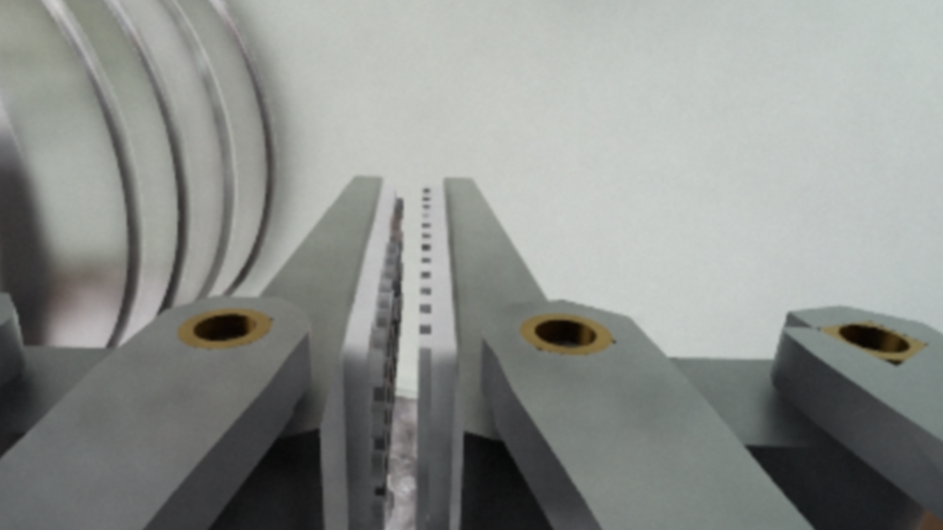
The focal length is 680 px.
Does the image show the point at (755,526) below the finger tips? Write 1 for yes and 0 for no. 1
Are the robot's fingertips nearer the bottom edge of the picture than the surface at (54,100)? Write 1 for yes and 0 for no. 1
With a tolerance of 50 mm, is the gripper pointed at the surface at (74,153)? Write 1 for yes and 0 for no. 0
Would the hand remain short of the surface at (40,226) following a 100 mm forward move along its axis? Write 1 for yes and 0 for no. 0
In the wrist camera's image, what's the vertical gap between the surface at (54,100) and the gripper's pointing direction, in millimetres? 15 up
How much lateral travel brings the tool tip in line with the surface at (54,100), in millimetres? 85 to the left
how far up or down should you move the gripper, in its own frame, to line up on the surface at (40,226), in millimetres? 11 down
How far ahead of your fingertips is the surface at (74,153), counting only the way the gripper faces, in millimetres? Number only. 61
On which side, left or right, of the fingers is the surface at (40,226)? left
